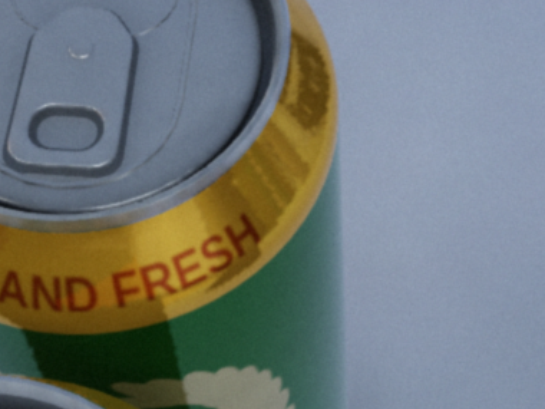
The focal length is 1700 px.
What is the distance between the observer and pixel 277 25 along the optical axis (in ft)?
0.727

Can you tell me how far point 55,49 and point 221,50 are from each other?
21 mm

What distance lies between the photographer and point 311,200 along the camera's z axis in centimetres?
22.7

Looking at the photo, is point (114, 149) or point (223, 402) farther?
point (223, 402)

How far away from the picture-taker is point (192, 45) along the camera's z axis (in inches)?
8.83

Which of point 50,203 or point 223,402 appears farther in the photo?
point 223,402

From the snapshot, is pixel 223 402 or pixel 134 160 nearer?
pixel 134 160

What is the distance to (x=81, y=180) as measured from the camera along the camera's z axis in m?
0.216

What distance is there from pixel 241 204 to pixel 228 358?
0.031 meters

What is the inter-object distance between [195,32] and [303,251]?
0.111ft

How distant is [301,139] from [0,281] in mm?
43

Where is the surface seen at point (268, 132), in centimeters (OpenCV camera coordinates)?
(0.0, -0.9, 21.9)

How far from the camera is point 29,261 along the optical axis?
215 mm

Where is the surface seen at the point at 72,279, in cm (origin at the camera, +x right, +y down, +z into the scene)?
(-2.5, 0.9, 21.5)

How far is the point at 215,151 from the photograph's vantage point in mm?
217

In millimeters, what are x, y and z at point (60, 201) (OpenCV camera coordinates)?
(-26, 0, 214)

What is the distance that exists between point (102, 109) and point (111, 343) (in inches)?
1.22

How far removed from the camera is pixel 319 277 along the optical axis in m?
0.249

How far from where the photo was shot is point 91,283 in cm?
21.5

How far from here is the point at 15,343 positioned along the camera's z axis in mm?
228
